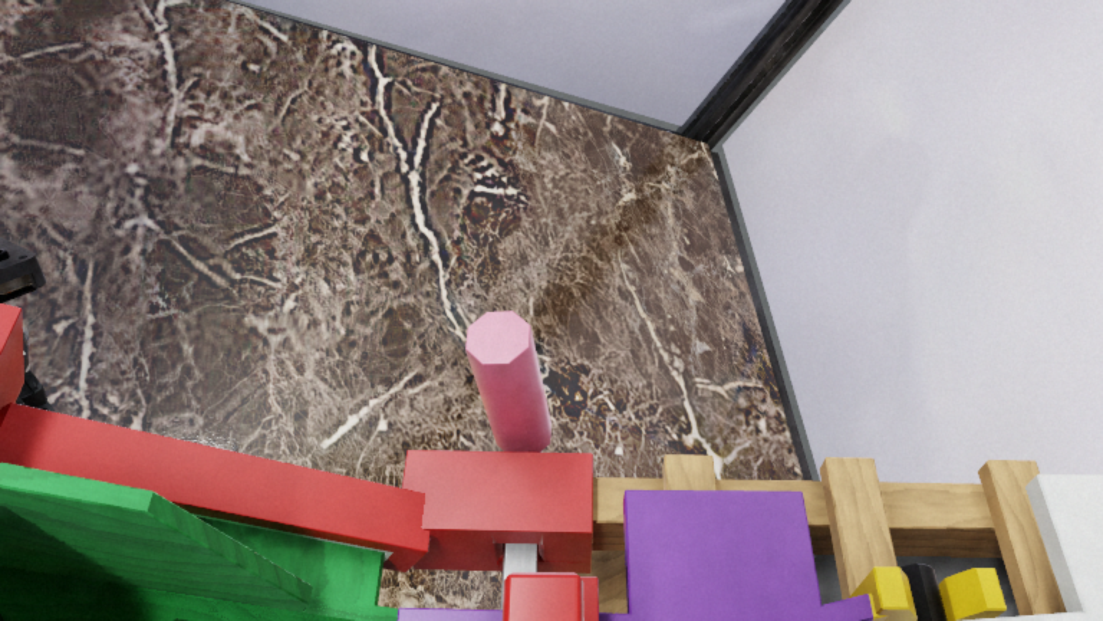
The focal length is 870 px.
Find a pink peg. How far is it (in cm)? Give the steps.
Location: (512, 339)
Opposite edges: (478, 389), (541, 376)
Apparent size = sqrt((541 - 478)**2 + (389 - 376)**2) = 64 px
True size ~ 1.3 cm
Depth = focal length * true size / apparent size = 870 * 1.3 / 64 = 17.7 cm
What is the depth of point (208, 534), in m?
0.134
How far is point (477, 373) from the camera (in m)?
0.165
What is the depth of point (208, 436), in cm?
49.0
